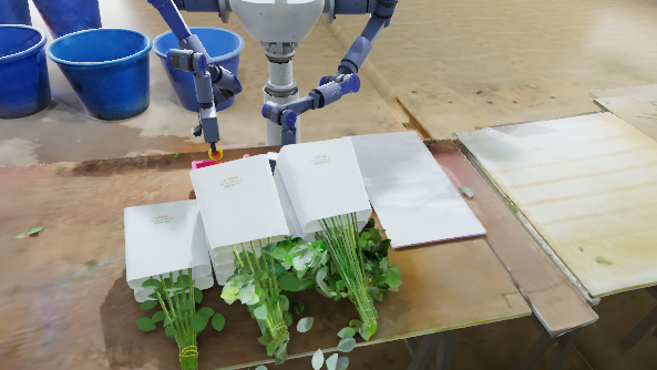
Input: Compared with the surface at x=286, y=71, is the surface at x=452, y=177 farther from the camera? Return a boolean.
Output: False
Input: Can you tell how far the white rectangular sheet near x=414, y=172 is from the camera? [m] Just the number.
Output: 1.62
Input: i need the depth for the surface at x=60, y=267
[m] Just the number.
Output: 1.23
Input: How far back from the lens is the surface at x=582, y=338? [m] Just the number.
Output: 2.06
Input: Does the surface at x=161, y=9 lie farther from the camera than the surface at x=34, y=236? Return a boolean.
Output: True
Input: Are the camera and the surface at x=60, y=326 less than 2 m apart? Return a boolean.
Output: True
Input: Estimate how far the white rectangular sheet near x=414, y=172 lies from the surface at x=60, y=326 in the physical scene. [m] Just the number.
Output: 1.19
